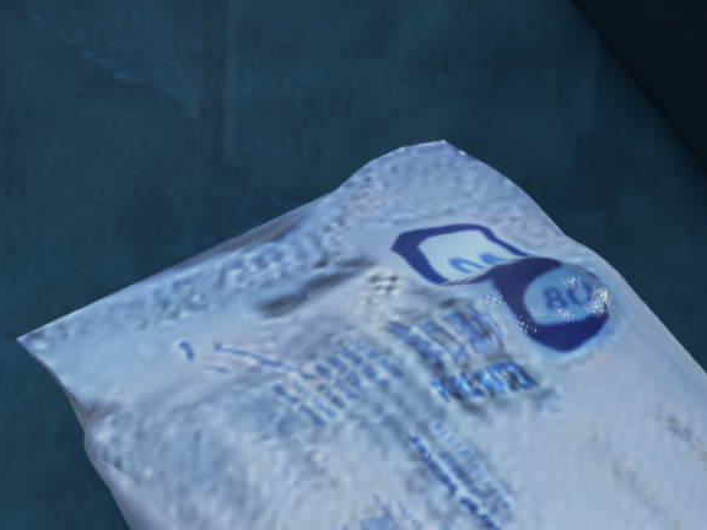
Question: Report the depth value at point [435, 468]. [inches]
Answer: 22.2 inches.

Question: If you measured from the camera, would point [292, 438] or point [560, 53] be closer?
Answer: Point [292, 438].

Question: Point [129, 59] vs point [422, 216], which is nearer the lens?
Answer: Point [422, 216].

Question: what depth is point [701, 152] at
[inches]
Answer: 28.7 inches.

